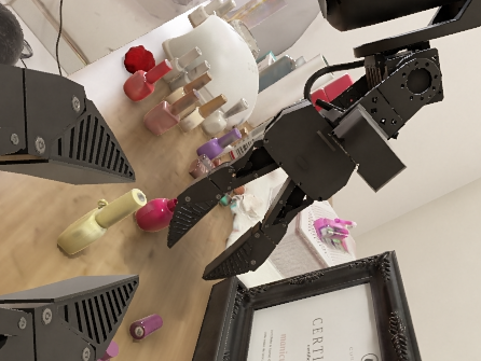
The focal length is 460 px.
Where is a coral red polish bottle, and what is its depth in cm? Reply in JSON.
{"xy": [131, 87], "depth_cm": 59.2}
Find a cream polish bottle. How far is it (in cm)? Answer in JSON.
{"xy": [187, 125], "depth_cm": 68.0}
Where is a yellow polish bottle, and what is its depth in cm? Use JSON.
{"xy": [78, 241], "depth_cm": 38.8}
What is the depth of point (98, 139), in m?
0.17
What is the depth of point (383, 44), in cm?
37.8
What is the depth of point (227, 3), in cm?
94.3
